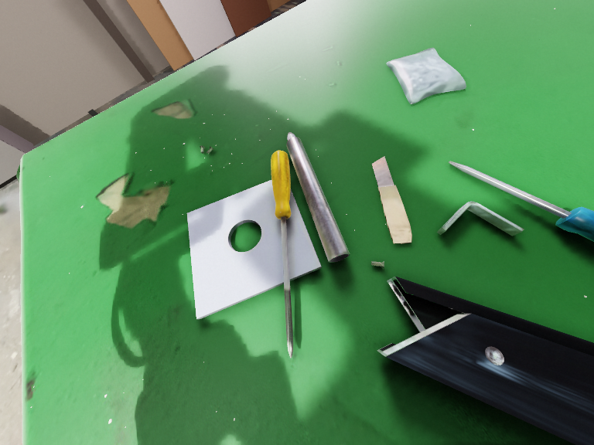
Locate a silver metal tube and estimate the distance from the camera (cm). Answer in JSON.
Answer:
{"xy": [330, 245], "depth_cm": 15.8}

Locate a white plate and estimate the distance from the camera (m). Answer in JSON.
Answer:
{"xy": [216, 272], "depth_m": 0.175}

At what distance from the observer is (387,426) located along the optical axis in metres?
0.119

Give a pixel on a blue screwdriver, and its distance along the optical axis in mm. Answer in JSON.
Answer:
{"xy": [578, 224], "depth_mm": 140}

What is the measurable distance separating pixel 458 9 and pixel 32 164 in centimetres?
82.3

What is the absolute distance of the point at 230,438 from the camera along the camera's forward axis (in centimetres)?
12.7

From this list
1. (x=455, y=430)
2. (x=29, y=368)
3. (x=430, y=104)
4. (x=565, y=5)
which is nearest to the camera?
(x=455, y=430)

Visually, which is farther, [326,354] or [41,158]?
[41,158]

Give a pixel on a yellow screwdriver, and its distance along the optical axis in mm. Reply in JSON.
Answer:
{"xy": [278, 191], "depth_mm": 185}

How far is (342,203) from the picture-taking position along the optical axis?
19.6 cm

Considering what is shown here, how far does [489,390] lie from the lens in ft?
0.325

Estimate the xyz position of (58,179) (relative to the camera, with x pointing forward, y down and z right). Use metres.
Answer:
(0.293, -0.068, -0.380)

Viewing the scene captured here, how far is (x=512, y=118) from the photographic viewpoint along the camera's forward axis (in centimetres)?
21.3

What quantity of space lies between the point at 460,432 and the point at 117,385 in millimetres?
251

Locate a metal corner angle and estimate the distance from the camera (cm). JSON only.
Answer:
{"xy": [499, 219], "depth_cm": 15.6}

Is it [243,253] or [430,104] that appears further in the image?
[430,104]

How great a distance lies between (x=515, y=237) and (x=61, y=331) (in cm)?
42.7

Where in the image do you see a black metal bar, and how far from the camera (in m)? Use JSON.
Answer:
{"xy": [462, 347], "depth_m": 0.109}

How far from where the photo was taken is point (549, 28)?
0.908ft

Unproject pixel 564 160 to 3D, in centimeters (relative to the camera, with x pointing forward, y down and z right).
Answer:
(18.1, -6.1, 26.3)

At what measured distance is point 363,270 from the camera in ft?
0.534

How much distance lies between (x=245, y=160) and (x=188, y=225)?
4.36 inches

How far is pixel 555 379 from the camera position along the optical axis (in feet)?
0.319
